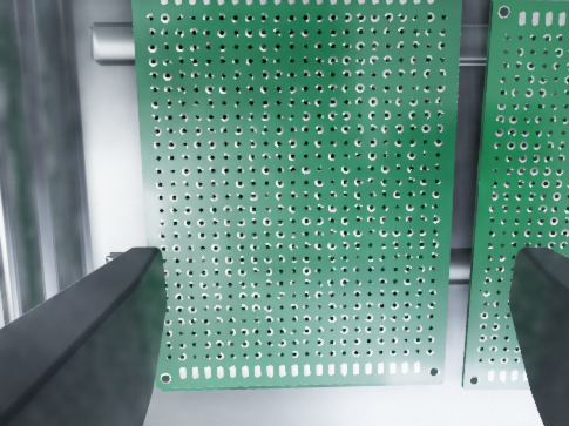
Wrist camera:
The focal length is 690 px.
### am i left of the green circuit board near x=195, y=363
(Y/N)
N

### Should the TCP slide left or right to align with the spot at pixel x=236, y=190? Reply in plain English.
Relative to my fingers, the spot at pixel x=236, y=190 is on my left.

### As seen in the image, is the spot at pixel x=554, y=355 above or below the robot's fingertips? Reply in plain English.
In the image, the spot at pixel x=554, y=355 is below the robot's fingertips.

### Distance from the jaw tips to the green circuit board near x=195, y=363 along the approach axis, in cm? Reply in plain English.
Moving straight along its axis, the tool tip reaches the level of the green circuit board near x=195, y=363 after 2.4 cm.

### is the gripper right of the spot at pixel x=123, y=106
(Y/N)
Y

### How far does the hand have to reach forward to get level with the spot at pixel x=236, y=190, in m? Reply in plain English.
For the fingertips to be even with the spot at pixel x=236, y=190, the arm must advance 0.032 m.

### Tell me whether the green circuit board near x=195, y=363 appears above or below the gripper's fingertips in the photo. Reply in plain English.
The green circuit board near x=195, y=363 appears below the gripper's fingertips in the photo.

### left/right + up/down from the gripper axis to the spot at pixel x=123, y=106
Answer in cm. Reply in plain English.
The sideways and vertical offset from the gripper's axis to the spot at pixel x=123, y=106 is 4.0 cm to the left and 1.4 cm up.

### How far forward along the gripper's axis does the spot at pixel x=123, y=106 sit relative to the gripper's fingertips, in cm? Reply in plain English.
Counting only the direction the gripper points, the spot at pixel x=123, y=106 is ahead of the jaw tips by 4.1 cm.

